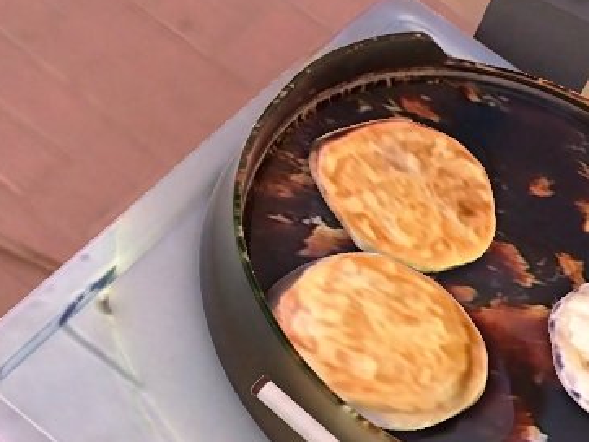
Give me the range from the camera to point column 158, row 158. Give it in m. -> 2.57 m
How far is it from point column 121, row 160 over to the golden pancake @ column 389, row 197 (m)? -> 0.99 m
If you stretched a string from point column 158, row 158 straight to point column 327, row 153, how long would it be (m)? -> 0.96 m
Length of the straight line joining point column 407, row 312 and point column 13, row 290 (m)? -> 0.98 m
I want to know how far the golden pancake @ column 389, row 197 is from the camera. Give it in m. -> 1.62 m
